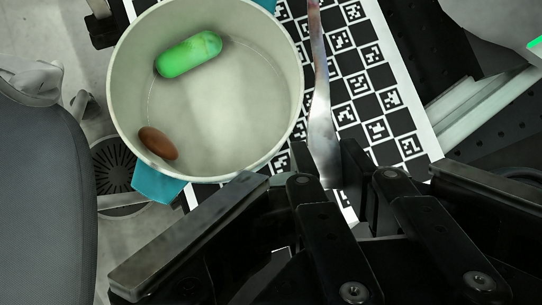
1. Under 13 cm from the camera, the toy cucumber @ [176, 64]? True or false?
false
2. Give me the depth of pixel [345, 53]. Tell me briefly.
Estimated at 30.5 cm.
3. is pixel [155, 229] more distant from the lens than pixel [410, 64]
True or false?
true
